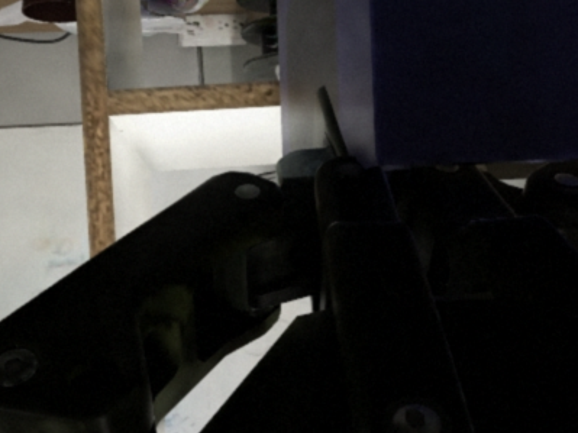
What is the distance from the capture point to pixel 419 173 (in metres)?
0.119

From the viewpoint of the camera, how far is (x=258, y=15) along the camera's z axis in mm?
1403

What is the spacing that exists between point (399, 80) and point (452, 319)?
1.46 inches

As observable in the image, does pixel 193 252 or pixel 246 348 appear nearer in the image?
pixel 193 252

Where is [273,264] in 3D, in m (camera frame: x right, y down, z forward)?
(-0.003, 0.008, 0.115)

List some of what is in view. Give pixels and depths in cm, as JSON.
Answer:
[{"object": "filament spool", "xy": [251, 0], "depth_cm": 130.0}, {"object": "white plastic bag", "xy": [155, 22], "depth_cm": 112.2}]

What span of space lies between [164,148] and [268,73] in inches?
35.12

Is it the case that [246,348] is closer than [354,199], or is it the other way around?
[354,199]

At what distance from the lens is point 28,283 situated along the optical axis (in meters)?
1.374

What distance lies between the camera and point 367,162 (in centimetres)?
11.5

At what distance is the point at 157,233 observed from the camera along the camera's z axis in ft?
0.331

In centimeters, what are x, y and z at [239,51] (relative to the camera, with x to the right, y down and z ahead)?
(-10.5, -35.2, 146.9)

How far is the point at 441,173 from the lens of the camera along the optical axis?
11.9 cm

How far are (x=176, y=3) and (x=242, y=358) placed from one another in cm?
73.5

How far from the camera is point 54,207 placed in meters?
1.388

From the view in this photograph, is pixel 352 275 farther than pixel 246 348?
No

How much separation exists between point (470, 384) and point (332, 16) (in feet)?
0.277

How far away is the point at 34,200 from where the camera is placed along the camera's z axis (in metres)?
1.381
